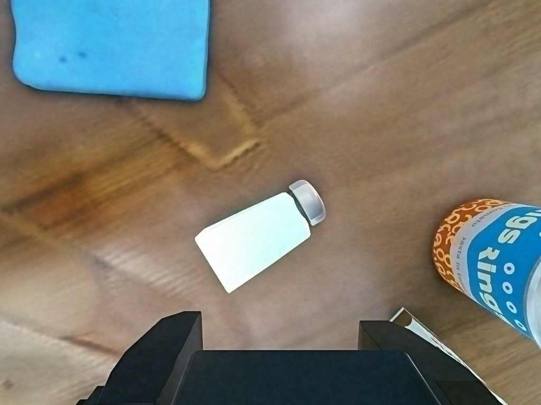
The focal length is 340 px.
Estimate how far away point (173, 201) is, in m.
0.21
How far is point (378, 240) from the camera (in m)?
0.22
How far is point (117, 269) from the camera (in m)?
0.22
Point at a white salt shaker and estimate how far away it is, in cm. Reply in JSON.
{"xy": [229, 252], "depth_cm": 18.4}
